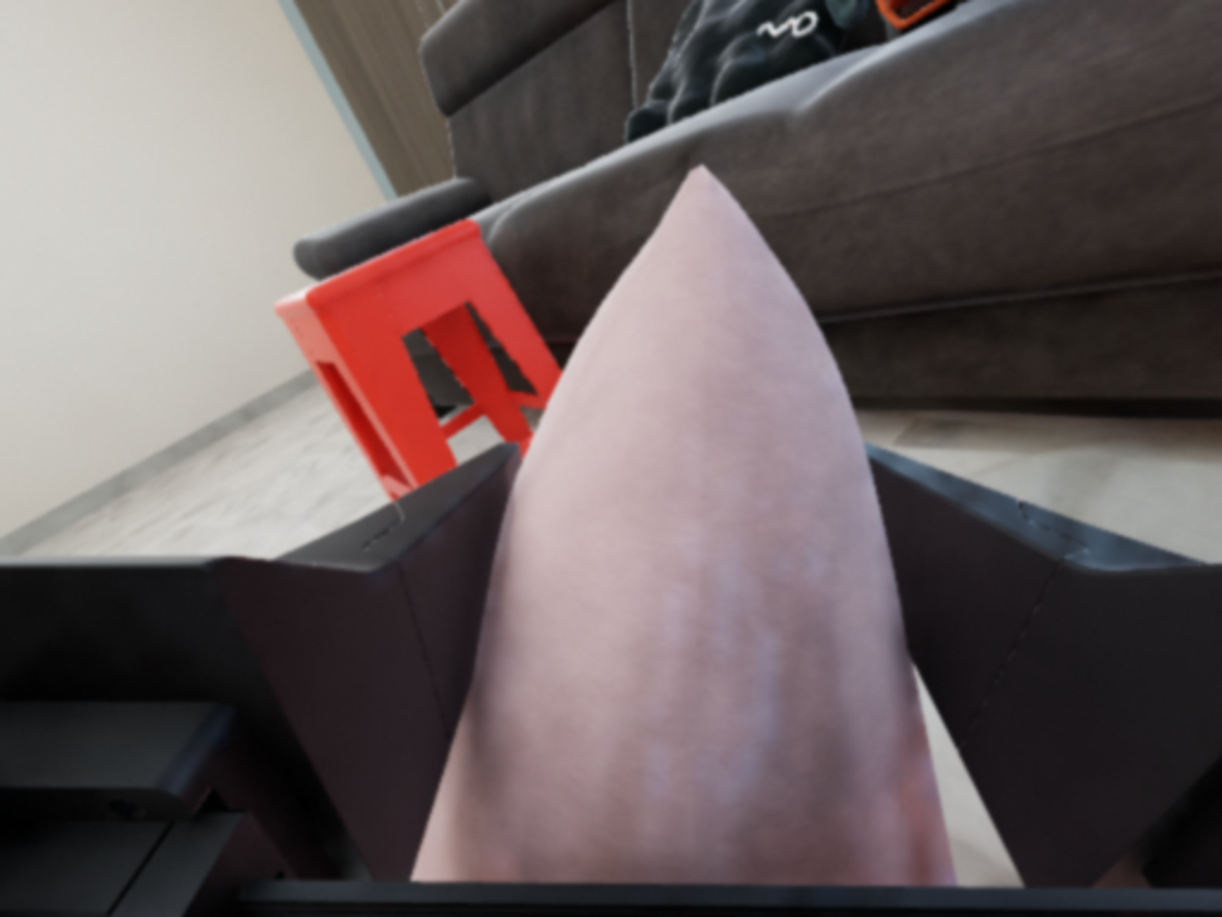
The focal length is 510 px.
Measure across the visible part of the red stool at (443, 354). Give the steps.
Physical size ≈ 34.0 cm
Edge pixels: (338, 414), (524, 309)
Size in pixels = √((524 − 338)² + (414 − 309)²) = 214 px
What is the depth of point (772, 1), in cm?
79.0
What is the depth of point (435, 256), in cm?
66.0
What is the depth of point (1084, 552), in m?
0.060
